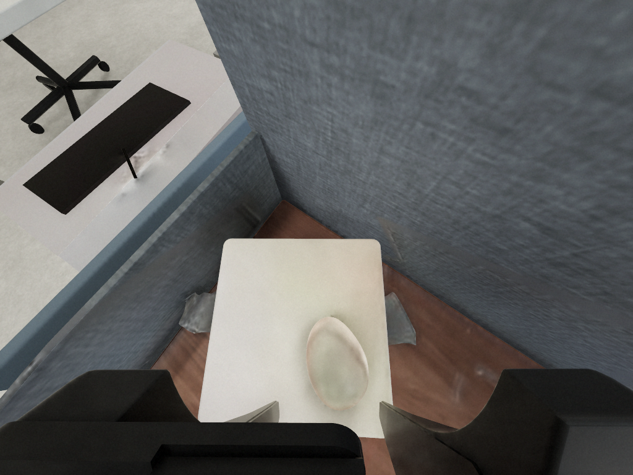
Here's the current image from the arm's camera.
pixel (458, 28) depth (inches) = 2.7
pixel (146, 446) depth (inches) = 1.2
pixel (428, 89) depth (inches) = 3.5
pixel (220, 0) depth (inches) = 4.5
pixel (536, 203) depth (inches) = 4.0
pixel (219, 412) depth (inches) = 6.0
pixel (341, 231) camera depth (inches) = 12.3
